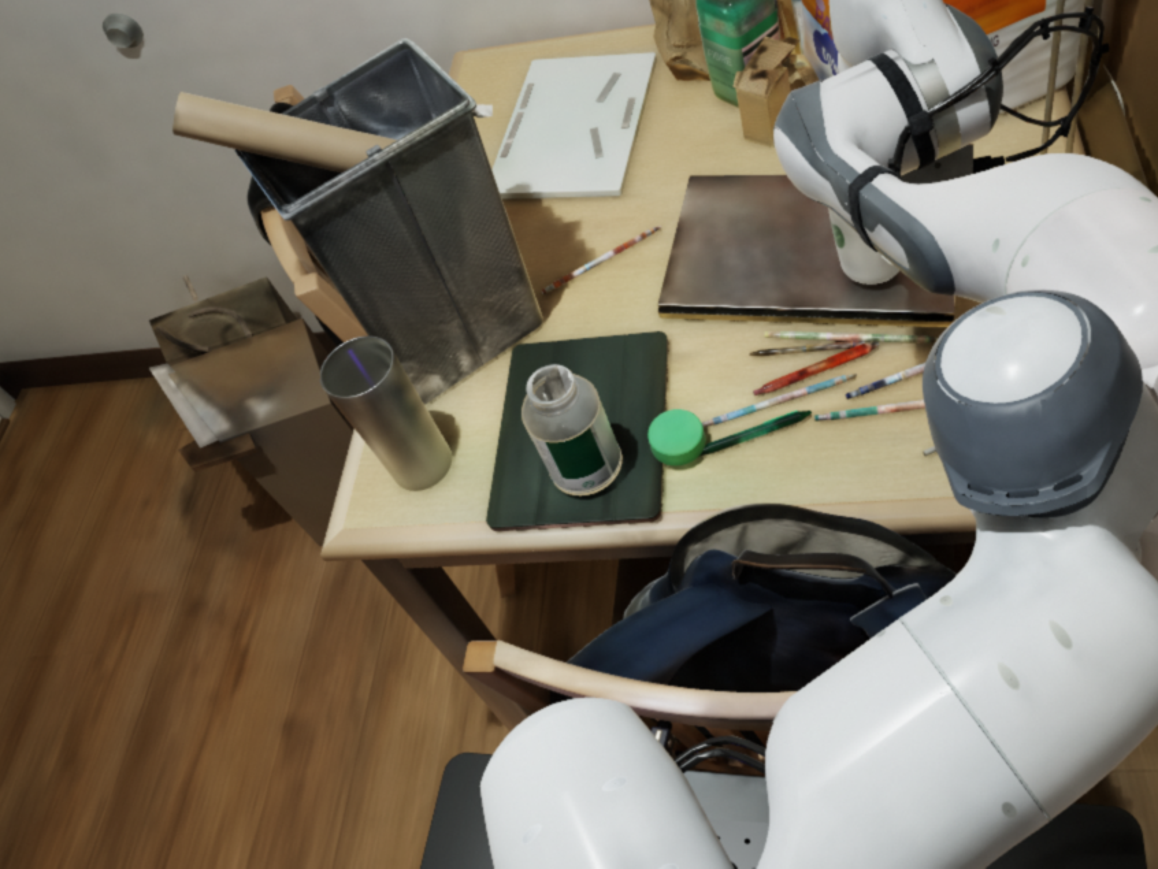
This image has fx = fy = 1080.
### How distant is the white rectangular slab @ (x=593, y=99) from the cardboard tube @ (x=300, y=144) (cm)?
60.0

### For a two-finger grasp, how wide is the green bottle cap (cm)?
5.9

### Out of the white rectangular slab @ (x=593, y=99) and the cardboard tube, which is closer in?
cardboard tube

